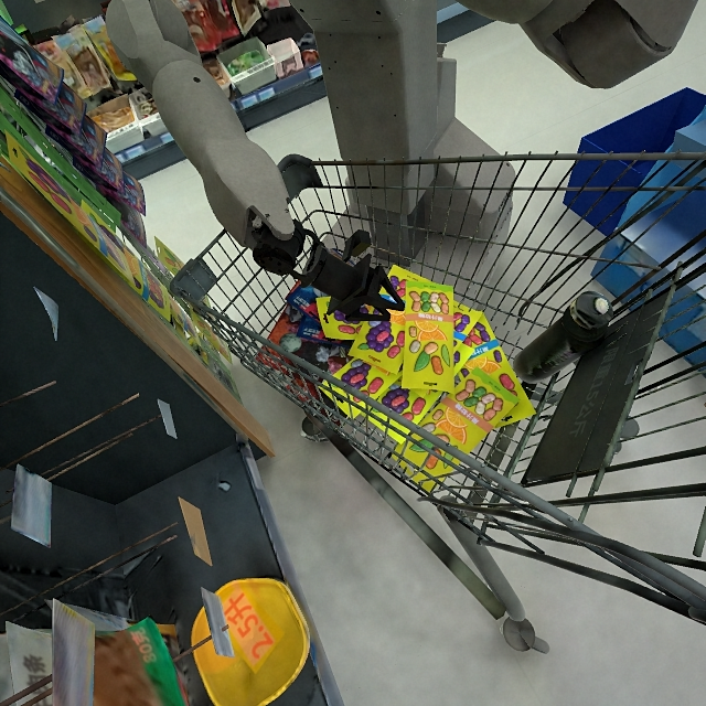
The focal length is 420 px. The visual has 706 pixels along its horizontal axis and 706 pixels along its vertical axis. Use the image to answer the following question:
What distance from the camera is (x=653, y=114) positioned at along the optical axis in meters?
1.425

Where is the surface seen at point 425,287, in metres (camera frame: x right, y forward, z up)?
(0.144, 0.839, 0.131)

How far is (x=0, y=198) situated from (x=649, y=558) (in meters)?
0.670

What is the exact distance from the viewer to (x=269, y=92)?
2.124m

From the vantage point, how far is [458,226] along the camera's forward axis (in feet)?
3.966

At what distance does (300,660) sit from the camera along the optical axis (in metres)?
0.758

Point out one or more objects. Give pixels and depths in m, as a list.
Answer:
- grey wire shopping cart (586,446): 0.488 m

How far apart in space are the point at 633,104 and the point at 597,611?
77.86 inches

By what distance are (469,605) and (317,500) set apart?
1.476 feet

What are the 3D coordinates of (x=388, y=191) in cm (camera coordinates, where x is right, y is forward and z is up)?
(8.6, 100.5, 38.6)

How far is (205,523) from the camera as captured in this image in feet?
3.280

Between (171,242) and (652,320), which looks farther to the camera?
(171,242)

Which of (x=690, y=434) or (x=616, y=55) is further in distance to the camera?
(x=690, y=434)

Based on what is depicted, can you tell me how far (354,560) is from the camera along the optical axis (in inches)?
41.94

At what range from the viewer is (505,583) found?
755 millimetres

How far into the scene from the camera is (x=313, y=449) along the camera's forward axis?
1.241 m

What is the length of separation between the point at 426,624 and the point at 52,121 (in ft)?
4.170

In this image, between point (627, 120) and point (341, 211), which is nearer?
point (627, 120)
